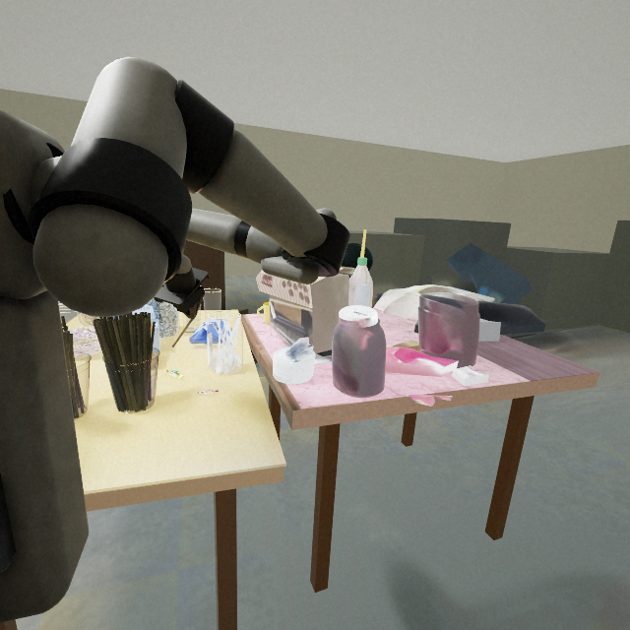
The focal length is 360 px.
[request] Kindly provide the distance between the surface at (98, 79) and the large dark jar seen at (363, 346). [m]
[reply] 0.676
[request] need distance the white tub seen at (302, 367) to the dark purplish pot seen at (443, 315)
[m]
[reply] 0.447
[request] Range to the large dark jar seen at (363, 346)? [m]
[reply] 0.846
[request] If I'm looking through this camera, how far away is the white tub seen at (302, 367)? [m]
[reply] 0.932
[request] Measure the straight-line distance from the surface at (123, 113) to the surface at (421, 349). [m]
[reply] 1.029
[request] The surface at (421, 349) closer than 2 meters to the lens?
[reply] yes
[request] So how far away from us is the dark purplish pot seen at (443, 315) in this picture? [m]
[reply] 1.055
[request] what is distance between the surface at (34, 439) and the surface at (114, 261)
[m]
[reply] 0.172
